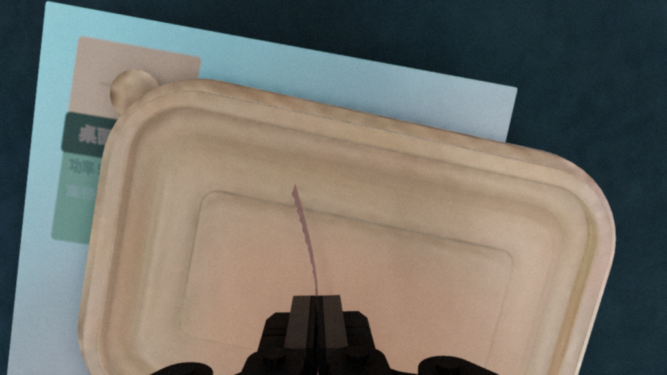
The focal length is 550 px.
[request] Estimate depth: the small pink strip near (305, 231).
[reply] About 159 millimeters
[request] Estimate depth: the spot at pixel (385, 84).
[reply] About 191 millimeters
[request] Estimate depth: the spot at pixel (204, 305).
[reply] About 195 millimeters
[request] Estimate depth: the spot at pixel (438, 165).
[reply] About 194 millimeters
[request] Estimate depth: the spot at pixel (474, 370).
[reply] About 110 millimeters
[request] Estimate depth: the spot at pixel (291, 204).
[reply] About 191 millimeters
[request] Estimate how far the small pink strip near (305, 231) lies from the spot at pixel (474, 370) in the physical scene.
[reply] About 66 millimeters
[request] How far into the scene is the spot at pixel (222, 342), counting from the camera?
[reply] About 198 millimeters
